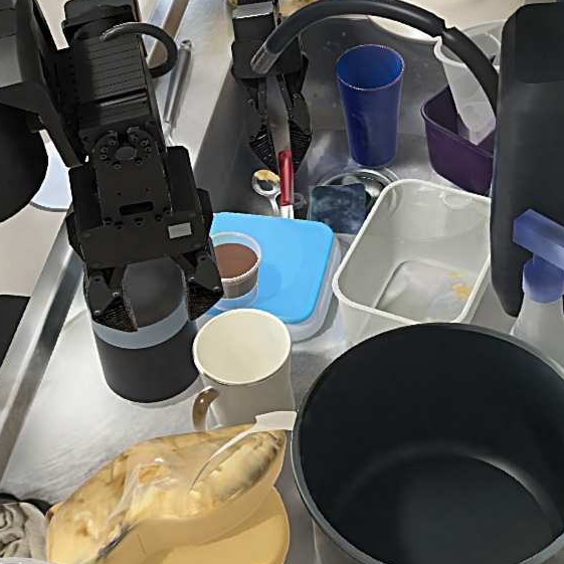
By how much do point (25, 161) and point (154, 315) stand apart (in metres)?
0.38

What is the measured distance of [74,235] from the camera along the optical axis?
804 millimetres

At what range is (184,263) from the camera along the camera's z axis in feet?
2.79

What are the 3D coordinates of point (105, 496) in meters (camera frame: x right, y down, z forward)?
(-0.140, 0.170, 0.988)

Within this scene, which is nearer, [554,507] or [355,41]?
[554,507]

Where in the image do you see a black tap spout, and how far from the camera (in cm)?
(385, 8), 114.8 cm

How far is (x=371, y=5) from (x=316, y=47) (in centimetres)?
44.8

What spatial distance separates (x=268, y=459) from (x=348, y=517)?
11.2 centimetres

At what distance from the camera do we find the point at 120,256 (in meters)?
0.80

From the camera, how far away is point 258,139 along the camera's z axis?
1484 millimetres

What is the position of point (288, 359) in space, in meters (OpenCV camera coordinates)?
(0.005, 0.066, 1.062)

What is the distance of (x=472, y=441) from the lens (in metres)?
1.09

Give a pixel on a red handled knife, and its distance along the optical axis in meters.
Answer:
(284, 160), 1.513 meters

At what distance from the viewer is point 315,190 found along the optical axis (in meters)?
1.50

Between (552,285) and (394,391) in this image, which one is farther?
(394,391)

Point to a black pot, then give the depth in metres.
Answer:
(418, 424), 1.085 metres

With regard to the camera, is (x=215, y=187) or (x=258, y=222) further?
(x=215, y=187)

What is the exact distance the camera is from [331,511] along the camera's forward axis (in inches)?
41.75

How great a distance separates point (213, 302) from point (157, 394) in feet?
0.86

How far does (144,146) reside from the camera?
687mm
